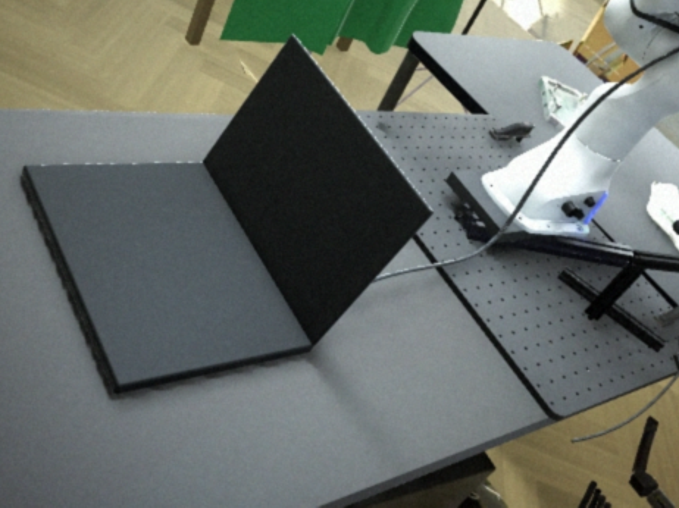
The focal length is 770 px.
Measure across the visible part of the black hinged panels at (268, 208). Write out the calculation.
Actual size ~ 38.4 cm
Edges: (76, 302), (386, 151)
Apparent size = sqrt((386 - 76)**2 + (302 - 151)**2) = 345 px
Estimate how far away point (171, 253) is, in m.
0.937
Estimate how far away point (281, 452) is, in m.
0.820
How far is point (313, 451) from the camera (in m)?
0.839
